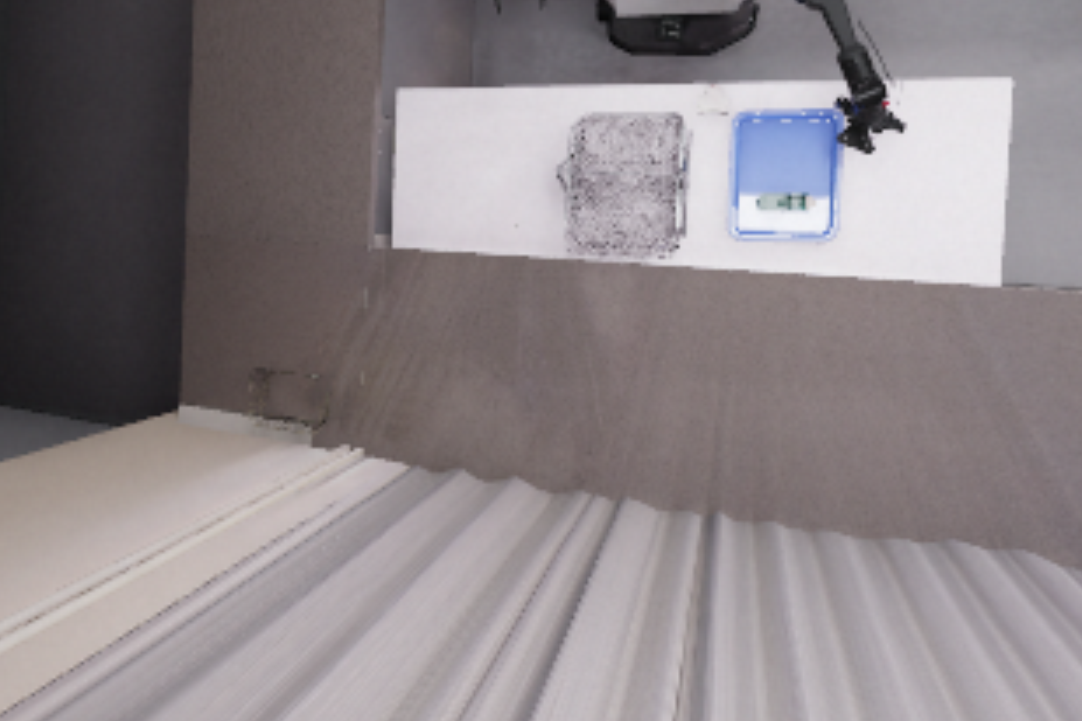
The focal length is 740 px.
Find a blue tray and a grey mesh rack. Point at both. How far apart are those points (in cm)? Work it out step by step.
Blue tray: at (807, 141), depth ≈ 181.3 cm
Grey mesh rack: at (569, 232), depth ≈ 181.0 cm
Offset in the image plane ≈ 62.7 cm
Depth offset = 181.3 - 181.0 = 0.3 cm
Total distance = √(offset in the image plane² + depth offset²) = √(62.7² + 0.3²) = 62.7 cm
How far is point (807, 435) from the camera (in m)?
1.740
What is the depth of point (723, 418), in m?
1.793
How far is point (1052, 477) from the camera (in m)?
1.603
